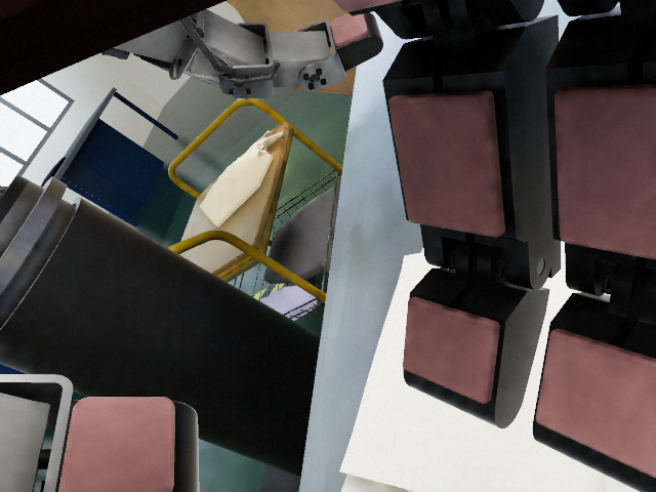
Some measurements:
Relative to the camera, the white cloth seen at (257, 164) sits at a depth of 54.4 in.
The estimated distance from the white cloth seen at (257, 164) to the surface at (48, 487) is 52.0 in.
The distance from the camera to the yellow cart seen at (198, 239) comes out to 41.6 in.
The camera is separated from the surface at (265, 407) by 21.3 in.
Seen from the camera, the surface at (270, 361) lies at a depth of 21.4 in.
